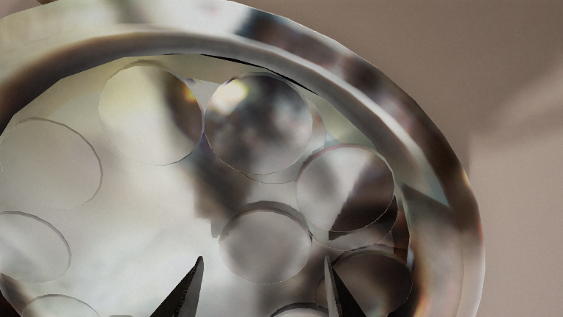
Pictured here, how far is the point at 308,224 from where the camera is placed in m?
0.10

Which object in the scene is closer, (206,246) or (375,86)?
(375,86)

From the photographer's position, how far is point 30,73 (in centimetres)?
8.2

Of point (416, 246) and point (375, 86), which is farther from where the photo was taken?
point (416, 246)

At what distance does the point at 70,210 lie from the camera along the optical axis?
3.94 inches

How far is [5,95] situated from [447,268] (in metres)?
0.11

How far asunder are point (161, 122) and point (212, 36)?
0.03 meters

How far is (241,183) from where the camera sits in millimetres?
97

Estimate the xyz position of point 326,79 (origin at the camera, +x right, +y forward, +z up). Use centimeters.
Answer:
(0.9, 7.9, 1.6)

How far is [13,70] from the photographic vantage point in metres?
0.08

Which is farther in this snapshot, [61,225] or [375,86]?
[61,225]

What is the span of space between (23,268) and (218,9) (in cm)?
9.4

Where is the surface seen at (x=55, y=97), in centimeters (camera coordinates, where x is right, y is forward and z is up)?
(-5.2, 8.8, 1.4)

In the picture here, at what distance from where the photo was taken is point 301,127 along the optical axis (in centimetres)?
8.7

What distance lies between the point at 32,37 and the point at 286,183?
6.1 centimetres

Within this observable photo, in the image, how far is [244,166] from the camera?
0.299 feet

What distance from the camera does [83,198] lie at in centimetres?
9.8
